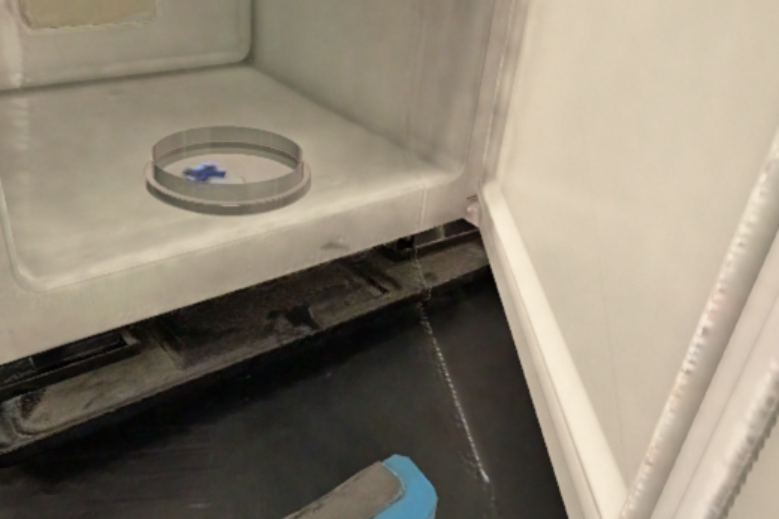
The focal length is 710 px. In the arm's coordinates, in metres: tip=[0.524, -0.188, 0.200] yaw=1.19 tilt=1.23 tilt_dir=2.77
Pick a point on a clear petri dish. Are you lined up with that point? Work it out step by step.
Clear petri dish: pixel (254, 156)
Where the gripper would land, going straight down: below the picture
Error right in the picture ≈ -0.050 m
Error up in the picture ≈ 0.281 m
Picture right, in the arm's axes = (cos(yaw), sin(yaw)) = (cos(1.19), sin(1.19)) = (0.372, 0.928)
Picture up, in the arm's axes = (-sin(yaw), cos(yaw)) = (-0.928, 0.372)
Move = error right · picture right + error up · picture up = -0.050 · (0.372, 0.928) + 0.281 · (-0.928, 0.372) = (-0.279, 0.058) m
Target = tip + move = (0.524, -0.188) + (-0.279, 0.058) = (0.245, -0.130) m
Length of the move = √((-0.279)² + 0.058²) = 0.285 m
Lined up (within 0.02 m)? 0.285 ≥ 0.02, so no
